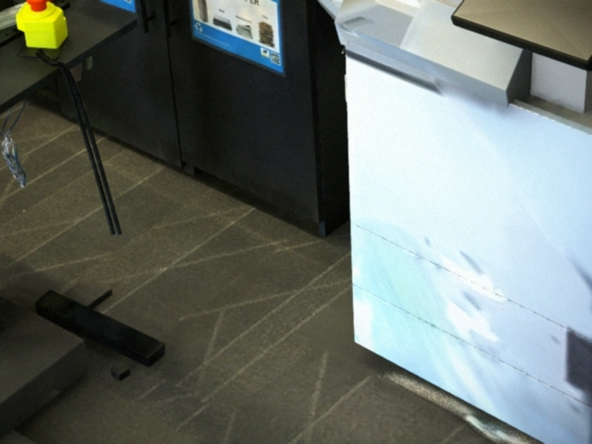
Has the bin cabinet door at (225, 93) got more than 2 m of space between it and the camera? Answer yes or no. yes
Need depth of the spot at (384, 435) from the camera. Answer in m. 3.20
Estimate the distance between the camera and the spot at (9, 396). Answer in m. 3.19
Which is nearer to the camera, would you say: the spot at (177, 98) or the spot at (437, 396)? spot at (437, 396)
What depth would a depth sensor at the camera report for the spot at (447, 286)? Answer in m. 3.06
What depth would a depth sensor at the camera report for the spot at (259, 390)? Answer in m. 3.33
